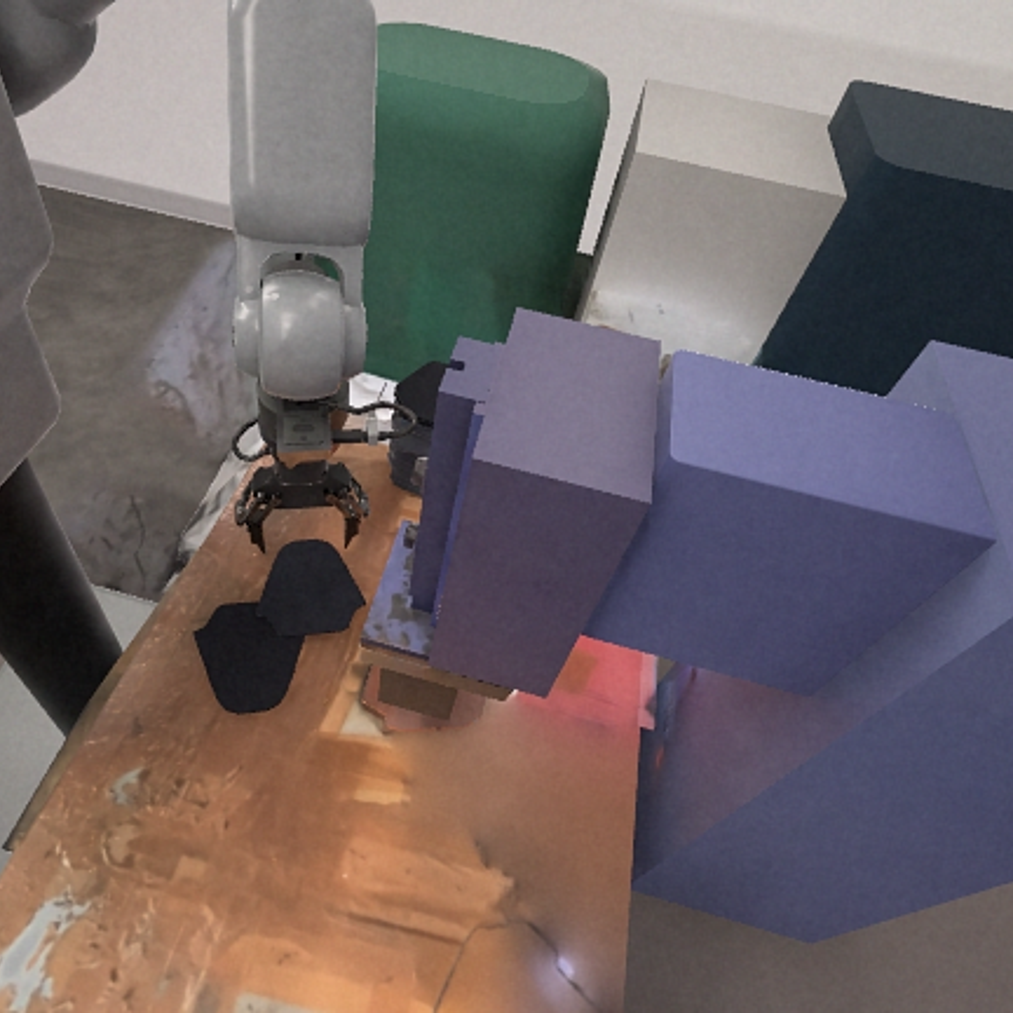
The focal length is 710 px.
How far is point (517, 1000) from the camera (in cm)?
54.1
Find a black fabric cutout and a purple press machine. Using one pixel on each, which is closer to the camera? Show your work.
Black fabric cutout: pixel (226, 650), depth ~ 69.6 cm
Purple press machine: pixel (535, 444), depth ~ 35.6 cm
Comparison: 35.6 < 69.6
Closer to the camera: purple press machine
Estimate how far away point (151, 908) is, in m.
0.554
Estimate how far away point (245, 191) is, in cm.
46.6
